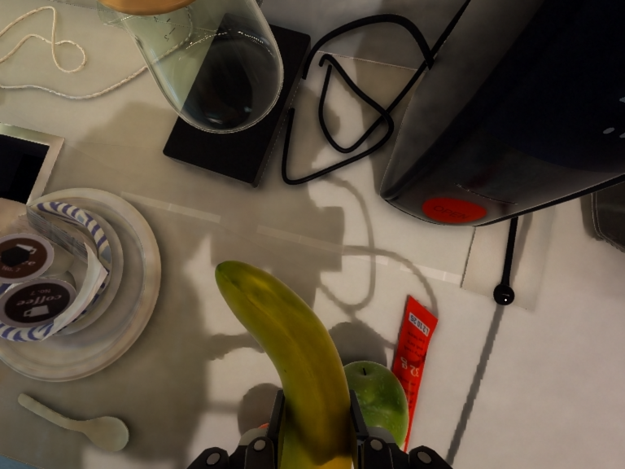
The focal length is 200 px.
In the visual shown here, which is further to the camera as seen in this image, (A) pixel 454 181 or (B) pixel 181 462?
(B) pixel 181 462

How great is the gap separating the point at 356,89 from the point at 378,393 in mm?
320

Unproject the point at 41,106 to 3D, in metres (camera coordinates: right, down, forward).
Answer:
(-0.381, -0.181, 0.285)

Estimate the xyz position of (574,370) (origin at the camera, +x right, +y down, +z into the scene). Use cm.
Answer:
(29.3, 15.2, 22.6)

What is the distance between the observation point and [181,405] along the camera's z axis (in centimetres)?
23.7

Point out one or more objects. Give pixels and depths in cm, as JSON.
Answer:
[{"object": "banana", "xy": [312, 387], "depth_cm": 10.7}, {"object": "coffee pod", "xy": [22, 264], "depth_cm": 20.2}, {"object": "cream spoon", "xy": [108, 440], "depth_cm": 23.1}]

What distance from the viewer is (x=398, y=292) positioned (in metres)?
0.24

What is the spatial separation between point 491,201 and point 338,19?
0.26 m

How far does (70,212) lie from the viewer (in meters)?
0.22

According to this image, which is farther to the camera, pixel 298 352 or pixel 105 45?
pixel 105 45

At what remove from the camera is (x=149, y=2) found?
5.06 inches

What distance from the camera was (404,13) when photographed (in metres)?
0.22

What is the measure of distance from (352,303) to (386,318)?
0.142 feet

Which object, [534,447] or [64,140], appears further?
[64,140]

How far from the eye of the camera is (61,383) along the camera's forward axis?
24.4cm

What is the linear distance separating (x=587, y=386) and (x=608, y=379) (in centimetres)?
2.4

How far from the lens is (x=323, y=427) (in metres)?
0.10

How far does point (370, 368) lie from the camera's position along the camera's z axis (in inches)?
8.00
